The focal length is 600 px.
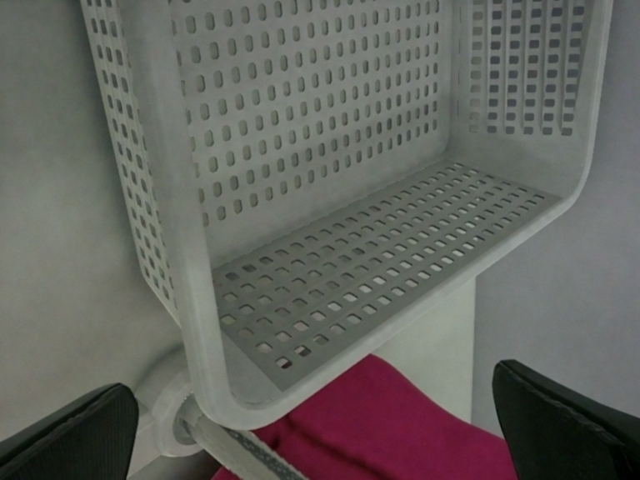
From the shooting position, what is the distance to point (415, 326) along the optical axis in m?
0.54

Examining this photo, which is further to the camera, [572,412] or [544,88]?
[544,88]

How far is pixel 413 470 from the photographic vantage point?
12.88 inches

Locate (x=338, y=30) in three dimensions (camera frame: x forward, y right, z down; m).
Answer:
(0.374, 0.012, -0.130)

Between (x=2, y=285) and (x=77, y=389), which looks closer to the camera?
(x=2, y=285)

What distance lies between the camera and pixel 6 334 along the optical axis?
27.4cm

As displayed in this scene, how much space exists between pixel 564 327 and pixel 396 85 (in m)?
0.29

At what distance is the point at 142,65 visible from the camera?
0.18m

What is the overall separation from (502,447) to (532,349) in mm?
279

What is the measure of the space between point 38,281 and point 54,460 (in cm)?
19.2

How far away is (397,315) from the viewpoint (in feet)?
1.03

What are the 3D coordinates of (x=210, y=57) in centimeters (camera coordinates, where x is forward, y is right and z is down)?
(31.1, -5.6, -9.4)

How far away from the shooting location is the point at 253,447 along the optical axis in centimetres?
30.5

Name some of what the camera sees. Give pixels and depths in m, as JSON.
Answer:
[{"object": "white plastic basket", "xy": [186, 270], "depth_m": 0.208}]

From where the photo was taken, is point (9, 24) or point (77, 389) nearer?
point (9, 24)

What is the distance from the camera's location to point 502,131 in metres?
0.46

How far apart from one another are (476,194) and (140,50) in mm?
306

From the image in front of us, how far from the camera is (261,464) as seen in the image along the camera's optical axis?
0.30 meters
